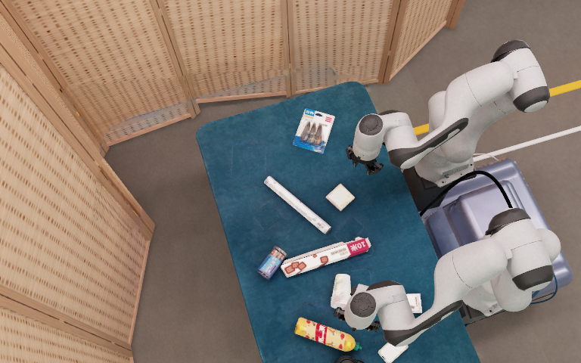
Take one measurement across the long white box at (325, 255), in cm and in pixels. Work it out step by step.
Actual size ≈ 33.2 cm
Edge pixels: (282, 269), (369, 241)
Apparent size = √((369 - 282)² + (269 - 241)²) = 91 px
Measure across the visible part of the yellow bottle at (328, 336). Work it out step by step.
Actual size ≈ 21.0 cm
Edge pixels: (296, 325), (354, 345)
Apparent size = √((354 - 296)² + (345 - 325)²) = 61 px
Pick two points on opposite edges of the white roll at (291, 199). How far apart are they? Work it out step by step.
Actual size ≈ 31.1 cm
Edge pixels: (266, 179), (329, 231)
Apparent size = √((329 - 266)² + (231 - 179)²) = 82 px
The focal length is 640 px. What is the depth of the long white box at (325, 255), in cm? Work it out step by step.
Distance from the camera = focal length × actual size / apparent size = 640 × 33.2 / 91 = 233.5 cm
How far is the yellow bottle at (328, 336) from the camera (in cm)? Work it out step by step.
Distance from the camera = focal length × actual size / apparent size = 640 × 21.0 / 61 = 220.3 cm
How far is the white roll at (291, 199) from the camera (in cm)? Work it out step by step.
Distance from the camera = focal length × actual size / apparent size = 640 × 31.1 / 82 = 242.7 cm
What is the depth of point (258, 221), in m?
2.41
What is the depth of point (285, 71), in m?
3.16
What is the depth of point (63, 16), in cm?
237.1
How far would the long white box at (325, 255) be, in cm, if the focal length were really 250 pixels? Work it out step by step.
Distance from the camera = focal length × actual size / apparent size = 250 × 33.2 / 91 = 91.2 cm
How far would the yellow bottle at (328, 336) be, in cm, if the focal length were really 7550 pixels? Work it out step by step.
Distance from the camera = focal length × actual size / apparent size = 7550 × 21.0 / 61 = 2599.2 cm
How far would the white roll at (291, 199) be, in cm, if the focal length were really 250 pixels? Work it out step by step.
Distance from the camera = focal length × actual size / apparent size = 250 × 31.1 / 82 = 94.8 cm
